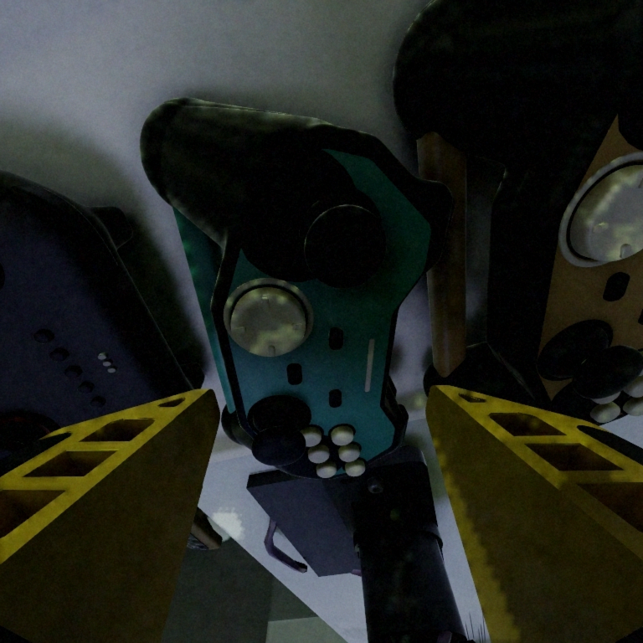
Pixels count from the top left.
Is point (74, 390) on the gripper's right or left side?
My answer: left.
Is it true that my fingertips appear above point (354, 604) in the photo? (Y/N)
Y.
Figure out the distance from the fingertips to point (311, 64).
That's about 10.9 cm.
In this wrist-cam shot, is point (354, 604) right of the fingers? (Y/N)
Y.
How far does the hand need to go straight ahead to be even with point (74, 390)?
Roughly 0.6 cm.
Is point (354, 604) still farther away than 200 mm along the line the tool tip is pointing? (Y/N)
N.
